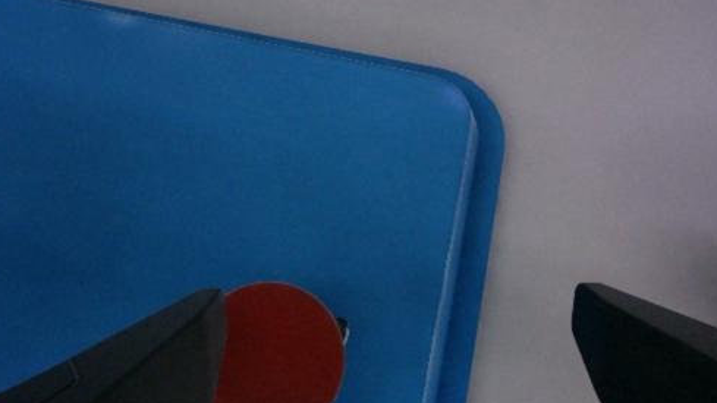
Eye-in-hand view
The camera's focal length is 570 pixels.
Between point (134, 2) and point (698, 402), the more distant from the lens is point (134, 2).
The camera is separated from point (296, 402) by five inches.
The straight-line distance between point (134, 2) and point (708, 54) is twelve inches.
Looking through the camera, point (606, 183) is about eleven inches away.
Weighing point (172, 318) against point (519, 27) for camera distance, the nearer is point (172, 318).
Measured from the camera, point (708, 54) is twelve inches away.
